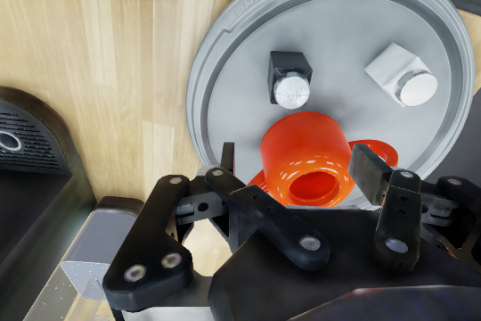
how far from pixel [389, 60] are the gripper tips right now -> approx. 0.158 m
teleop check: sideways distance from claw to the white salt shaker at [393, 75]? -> 0.104 m to the right
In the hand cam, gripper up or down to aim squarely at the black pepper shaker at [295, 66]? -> up
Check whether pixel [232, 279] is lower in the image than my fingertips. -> yes
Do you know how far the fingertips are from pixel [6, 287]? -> approx. 0.311 m
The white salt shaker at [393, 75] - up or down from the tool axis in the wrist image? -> up
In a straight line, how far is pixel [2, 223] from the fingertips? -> approx. 0.322 m
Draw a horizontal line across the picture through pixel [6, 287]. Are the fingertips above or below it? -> above
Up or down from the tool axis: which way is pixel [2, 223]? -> down
